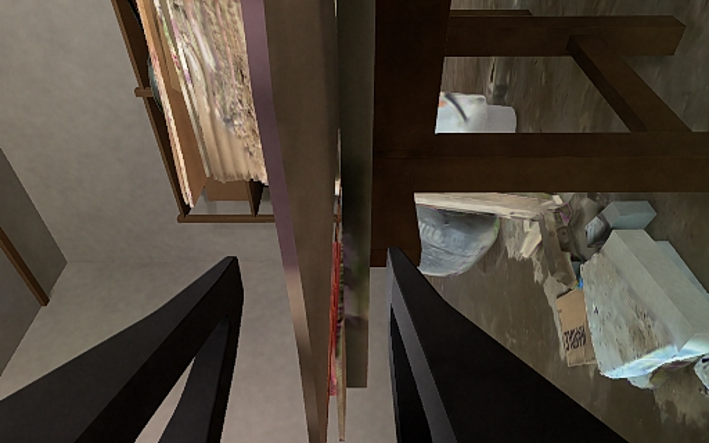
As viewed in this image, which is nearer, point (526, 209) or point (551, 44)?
point (551, 44)

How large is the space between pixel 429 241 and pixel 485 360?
113.0 centimetres

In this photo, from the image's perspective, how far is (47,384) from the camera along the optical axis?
68 millimetres

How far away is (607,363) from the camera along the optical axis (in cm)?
71.1

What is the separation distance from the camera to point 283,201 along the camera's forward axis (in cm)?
8.4

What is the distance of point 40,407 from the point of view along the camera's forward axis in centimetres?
6.3

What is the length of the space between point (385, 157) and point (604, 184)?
20.0cm

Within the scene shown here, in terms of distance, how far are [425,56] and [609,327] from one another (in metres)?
0.53

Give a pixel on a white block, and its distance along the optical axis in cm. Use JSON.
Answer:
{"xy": [632, 334], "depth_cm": 64.5}

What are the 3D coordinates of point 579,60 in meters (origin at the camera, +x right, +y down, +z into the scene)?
(0.283, -0.203, 0.616)

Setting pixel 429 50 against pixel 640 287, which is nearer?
pixel 429 50

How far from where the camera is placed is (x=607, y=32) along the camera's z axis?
2.108 ft

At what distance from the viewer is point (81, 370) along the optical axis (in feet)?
0.23

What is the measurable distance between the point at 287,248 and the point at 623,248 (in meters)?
0.68

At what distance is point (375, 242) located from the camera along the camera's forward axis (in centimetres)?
35.7

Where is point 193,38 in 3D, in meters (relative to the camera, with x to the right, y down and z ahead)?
(-0.136, -0.155, 0.412)

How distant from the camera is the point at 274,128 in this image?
75 millimetres

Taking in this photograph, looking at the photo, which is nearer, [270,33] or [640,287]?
[270,33]
